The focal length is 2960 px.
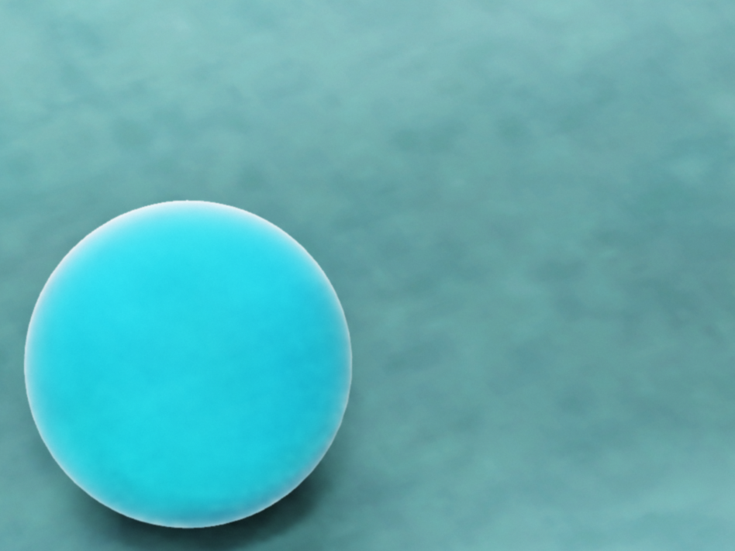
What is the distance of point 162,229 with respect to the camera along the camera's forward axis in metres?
0.565

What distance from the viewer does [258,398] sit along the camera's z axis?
0.555 m

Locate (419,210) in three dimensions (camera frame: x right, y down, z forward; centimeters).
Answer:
(1.2, -1.5, 66.6)

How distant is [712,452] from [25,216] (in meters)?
0.163

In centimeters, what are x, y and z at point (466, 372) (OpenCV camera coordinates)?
(2.1, 2.1, 62.8)

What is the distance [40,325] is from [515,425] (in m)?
0.108

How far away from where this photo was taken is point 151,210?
573mm

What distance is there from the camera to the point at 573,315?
0.642m

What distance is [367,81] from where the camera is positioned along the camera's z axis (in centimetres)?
69.9

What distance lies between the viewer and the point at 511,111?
692 millimetres

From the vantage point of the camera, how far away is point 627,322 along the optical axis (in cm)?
64.1

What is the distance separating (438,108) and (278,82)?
38 mm

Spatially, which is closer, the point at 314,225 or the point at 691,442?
the point at 691,442

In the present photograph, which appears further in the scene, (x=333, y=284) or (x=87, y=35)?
(x=87, y=35)

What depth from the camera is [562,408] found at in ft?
2.038

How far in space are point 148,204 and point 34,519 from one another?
97 mm
